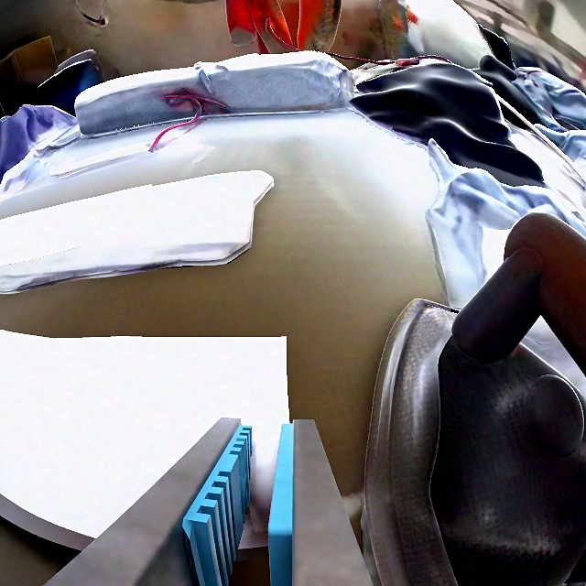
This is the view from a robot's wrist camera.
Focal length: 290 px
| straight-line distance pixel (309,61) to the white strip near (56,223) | 14.1 inches |
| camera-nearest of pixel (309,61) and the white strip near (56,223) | The white strip near (56,223) |
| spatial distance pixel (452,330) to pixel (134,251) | 7.7 inches |
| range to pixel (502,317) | 3.4 inches |
